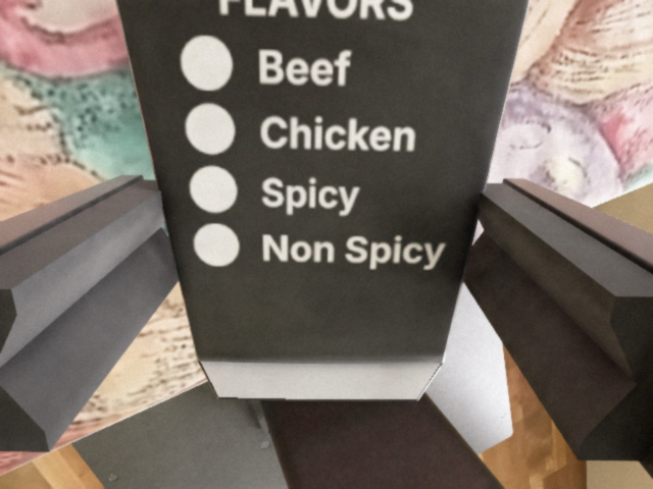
Which has the larger depth value, pixel [496, 432] or pixel [404, 386]? Reply in plain English. Looking at pixel [496, 432] and pixel [404, 386], the one further back is pixel [496, 432].
How far into the scene is pixel [123, 89], counting from the camera? Reply in plain English. From the lens, pixel [123, 89] is about 12.5cm away.
Estimate how far from the lens pixel [101, 153] is. Reply in plain English. Pixel [101, 153] is at a depth of 12.9cm.
Tell me which of pixel [593, 28] and pixel [478, 468] sits nearer to the lens. Reply in plain English. Between pixel [593, 28] and pixel [478, 468], the lens is nearest to pixel [593, 28].
Depth estimate for pixel [355, 206], please. Reply in plain English. Pixel [355, 206] is at a depth of 9.2cm.
What is the direct line distance between pixel [404, 386] and pixel [593, 28]? Reply in plain English. A straight line from pixel [404, 386] to pixel [593, 28] would be 15.0cm long.
